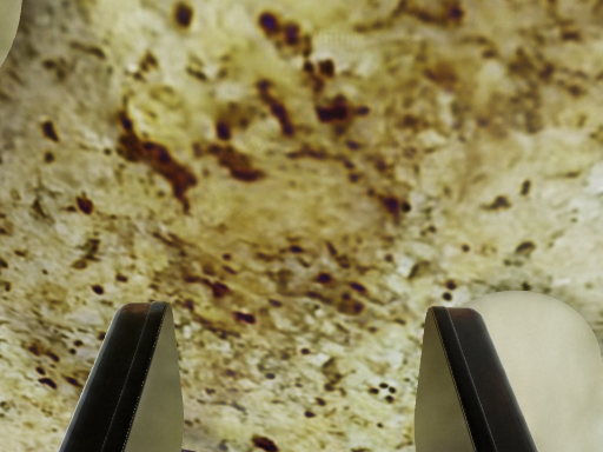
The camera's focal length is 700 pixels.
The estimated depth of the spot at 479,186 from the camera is 0.210m.
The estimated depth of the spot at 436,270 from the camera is 0.230m.
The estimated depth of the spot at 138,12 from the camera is 0.200m.
